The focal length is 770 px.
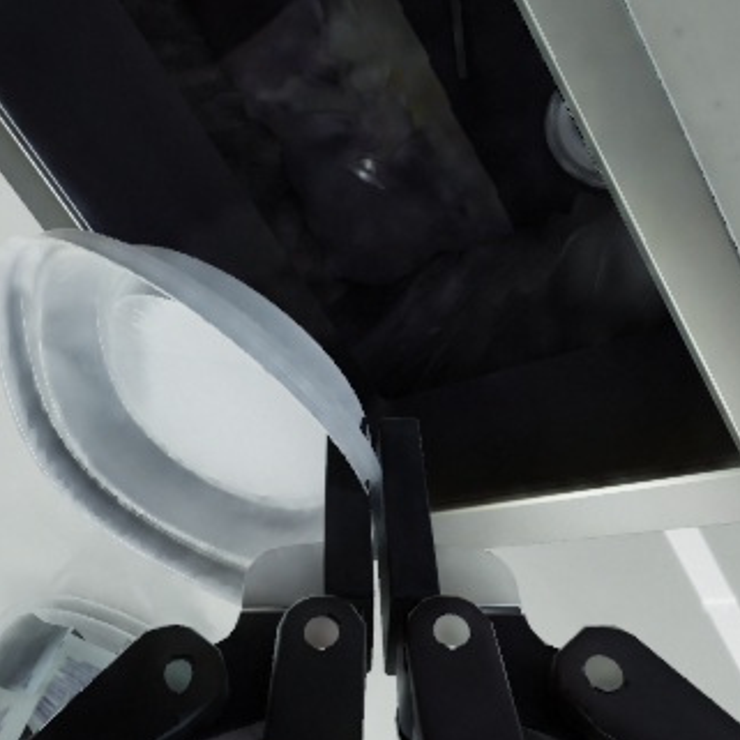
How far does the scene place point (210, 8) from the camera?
582mm

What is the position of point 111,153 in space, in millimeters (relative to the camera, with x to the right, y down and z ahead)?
(-89, -75, 257)

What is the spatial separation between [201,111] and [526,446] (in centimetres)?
43.4

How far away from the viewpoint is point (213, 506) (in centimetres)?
18.0

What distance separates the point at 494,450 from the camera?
263mm

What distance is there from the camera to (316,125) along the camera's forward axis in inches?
24.07

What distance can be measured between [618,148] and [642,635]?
0.158m

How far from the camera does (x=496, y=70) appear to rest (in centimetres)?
53.0

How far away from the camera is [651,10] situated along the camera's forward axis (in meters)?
0.147

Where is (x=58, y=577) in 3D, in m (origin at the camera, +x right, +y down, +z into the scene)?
(-0.163, 0.107, 0.401)

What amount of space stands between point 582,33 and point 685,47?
0.019 meters

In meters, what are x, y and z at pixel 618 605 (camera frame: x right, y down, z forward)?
(0.076, 0.071, 0.245)

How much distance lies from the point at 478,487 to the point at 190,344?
0.424 feet

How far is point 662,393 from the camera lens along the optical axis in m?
0.239

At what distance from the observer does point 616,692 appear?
9.8cm

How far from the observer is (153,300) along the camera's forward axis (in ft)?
0.465

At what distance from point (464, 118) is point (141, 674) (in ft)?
1.696
